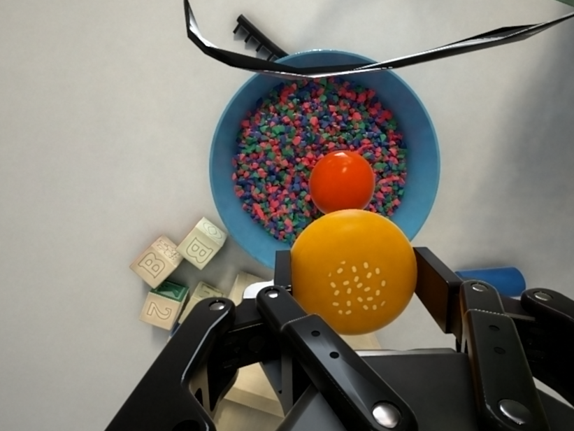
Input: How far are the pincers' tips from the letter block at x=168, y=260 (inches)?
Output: 7.4
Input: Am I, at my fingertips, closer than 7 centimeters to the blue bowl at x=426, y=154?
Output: No.
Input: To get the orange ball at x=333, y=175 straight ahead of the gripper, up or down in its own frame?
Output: up
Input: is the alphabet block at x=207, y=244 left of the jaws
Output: Yes.
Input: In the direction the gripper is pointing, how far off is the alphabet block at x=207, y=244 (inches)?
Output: 4.7
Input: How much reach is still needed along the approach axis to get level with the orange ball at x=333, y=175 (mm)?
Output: 70
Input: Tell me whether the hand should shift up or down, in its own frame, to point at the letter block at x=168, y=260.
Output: down
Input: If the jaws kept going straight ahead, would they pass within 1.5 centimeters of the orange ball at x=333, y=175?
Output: No.
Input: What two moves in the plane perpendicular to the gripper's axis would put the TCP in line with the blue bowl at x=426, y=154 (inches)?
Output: right by 3.1, up by 1.7
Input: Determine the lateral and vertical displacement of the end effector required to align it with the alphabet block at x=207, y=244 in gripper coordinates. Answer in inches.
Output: left by 3.9, down by 1.5
